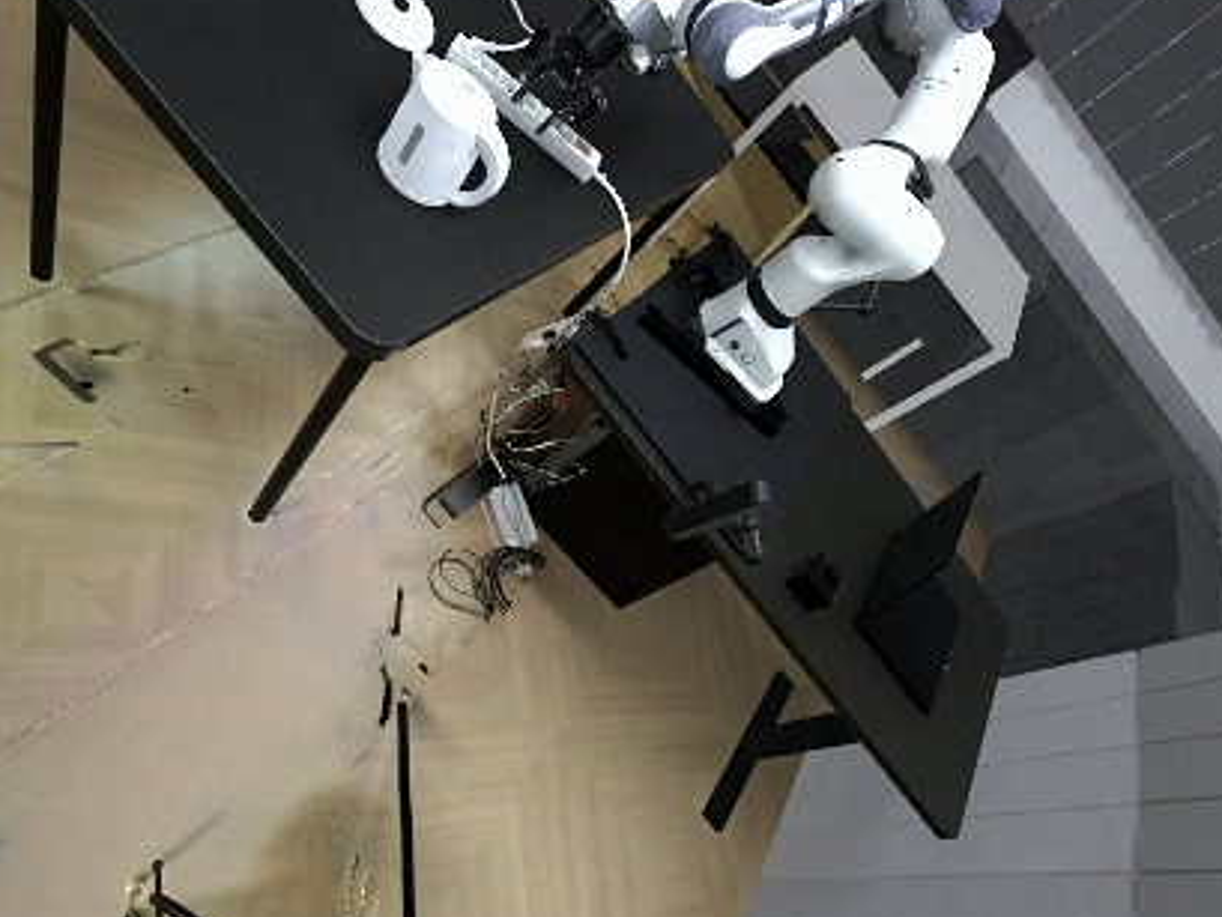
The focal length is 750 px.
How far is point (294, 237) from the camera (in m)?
1.023
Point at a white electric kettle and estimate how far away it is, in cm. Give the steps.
Pixel: (428, 168)
Endpoints: (394, 117), (507, 158)
Size in pixels = sqrt((507 - 394)^2 + (158 - 117)^2) = 120 px
Physical size: about 17.5 cm
Depth = focal length * physical size / size in pixels = 750 * 17.5 / 120 = 109.4 cm
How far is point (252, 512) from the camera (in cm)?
155.4
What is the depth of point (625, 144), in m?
1.580
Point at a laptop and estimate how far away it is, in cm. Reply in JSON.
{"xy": [915, 640], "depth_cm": 156.6}
